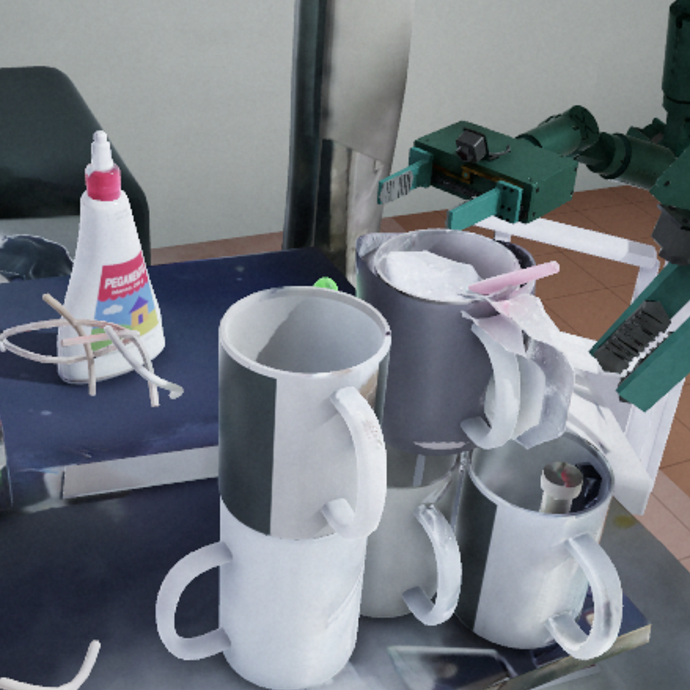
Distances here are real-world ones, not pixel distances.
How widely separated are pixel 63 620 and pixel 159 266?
42.1 centimetres

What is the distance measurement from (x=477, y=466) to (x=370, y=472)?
17.6 cm

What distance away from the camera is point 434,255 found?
554 mm

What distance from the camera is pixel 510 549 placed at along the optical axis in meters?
0.539

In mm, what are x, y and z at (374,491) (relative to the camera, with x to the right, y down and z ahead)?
(13, 63, 429)

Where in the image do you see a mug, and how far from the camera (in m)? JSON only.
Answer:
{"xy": [280, 637], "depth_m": 0.520}

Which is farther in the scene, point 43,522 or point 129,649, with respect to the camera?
point 43,522

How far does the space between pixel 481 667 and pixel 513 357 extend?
193 mm

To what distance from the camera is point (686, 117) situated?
1286 mm

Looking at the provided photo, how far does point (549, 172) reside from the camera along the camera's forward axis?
3.214ft

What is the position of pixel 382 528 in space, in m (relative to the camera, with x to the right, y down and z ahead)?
(0.021, 0.101, 0.551)

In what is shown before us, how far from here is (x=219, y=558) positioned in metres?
0.505

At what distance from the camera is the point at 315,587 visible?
0.503m

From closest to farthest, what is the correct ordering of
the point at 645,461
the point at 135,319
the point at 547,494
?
1. the point at 547,494
2. the point at 135,319
3. the point at 645,461

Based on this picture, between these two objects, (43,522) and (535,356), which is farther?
(43,522)

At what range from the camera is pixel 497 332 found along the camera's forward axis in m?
0.494

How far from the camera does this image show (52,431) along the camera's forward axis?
28.25 inches

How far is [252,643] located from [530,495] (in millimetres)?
197

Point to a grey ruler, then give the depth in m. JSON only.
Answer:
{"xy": [190, 467], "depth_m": 0.690}
